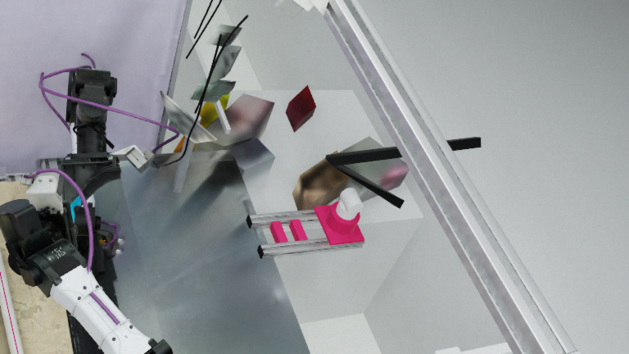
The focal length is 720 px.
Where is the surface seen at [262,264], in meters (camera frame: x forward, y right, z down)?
(1.909, -0.138, 0.232)

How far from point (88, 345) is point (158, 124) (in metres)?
0.573

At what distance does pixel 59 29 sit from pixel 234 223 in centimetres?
67.7

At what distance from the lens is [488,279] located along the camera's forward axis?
2.460 feet

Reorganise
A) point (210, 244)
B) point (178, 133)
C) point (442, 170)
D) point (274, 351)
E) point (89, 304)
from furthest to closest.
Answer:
point (210, 244)
point (274, 351)
point (178, 133)
point (89, 304)
point (442, 170)

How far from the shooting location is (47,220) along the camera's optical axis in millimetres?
1277

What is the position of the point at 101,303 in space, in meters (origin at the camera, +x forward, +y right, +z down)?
(1.123, -0.332, 0.198)

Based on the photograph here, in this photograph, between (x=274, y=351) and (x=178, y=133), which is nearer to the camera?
(x=178, y=133)

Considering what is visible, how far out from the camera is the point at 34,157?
6.293 feet

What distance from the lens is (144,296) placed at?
5.692ft

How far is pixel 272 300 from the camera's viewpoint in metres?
1.839

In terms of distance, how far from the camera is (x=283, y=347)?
5.759ft

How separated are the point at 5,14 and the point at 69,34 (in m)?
0.146

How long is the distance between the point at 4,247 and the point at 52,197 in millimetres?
562

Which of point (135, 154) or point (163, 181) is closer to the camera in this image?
point (135, 154)

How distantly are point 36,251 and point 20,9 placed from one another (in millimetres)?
654

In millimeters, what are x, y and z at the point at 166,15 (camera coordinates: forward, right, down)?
(1722, -354, -386)

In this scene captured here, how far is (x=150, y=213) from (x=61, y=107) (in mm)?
352

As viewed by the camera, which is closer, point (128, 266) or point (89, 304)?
point (89, 304)

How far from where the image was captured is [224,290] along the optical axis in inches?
71.50

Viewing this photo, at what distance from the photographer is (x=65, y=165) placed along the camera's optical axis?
53.58 inches

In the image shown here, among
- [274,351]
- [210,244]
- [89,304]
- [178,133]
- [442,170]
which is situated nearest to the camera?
[442,170]

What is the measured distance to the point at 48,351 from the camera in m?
1.577
